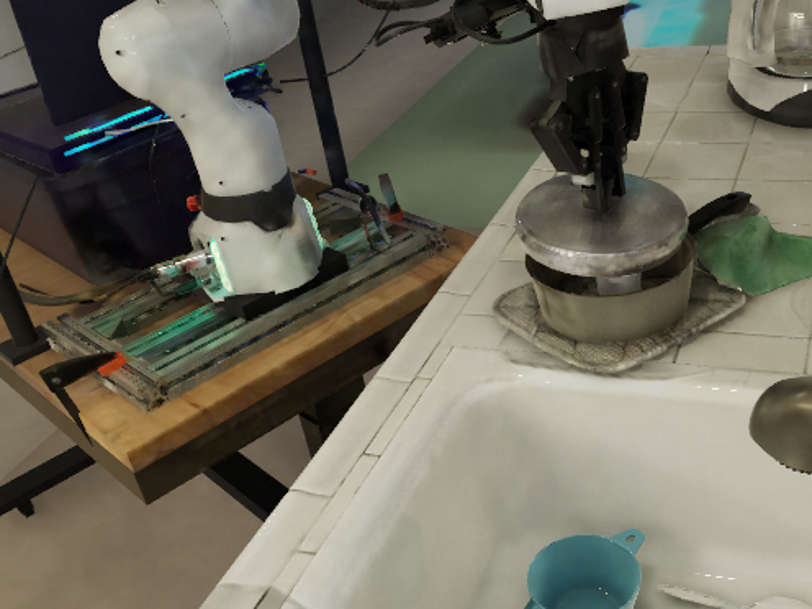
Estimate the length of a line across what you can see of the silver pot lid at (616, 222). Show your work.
Real span ≈ 15.1 cm
Opposite edges: (516, 222), (687, 222)
Span in pixels = 687 - 516 = 171 px
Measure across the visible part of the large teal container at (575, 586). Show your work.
Real span ≈ 9.8 cm
Opposite edges: (527, 574), (636, 594)
Span in pixels = sqrt((636 - 527)^2 + (594 - 574)^2) = 111 px
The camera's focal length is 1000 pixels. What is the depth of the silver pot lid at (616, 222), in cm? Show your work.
Distance from the camera = focal length * real span / span in pixels = 1000 * 15.1 / 171 = 88.3 cm
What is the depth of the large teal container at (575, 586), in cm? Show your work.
Distance from the camera = focal length * real span / span in pixels = 1000 * 9.8 / 111 = 88.3 cm
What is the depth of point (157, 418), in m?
1.212
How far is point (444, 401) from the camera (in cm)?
87.0
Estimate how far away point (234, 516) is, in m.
2.195
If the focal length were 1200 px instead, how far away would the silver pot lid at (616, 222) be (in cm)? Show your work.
Distance from the camera = focal length * real span / span in pixels = 1200 * 15.1 / 171 = 106.0 cm
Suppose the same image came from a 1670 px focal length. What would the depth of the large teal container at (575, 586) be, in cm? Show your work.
Distance from the camera = focal length * real span / span in pixels = 1670 * 9.8 / 111 = 147.4 cm
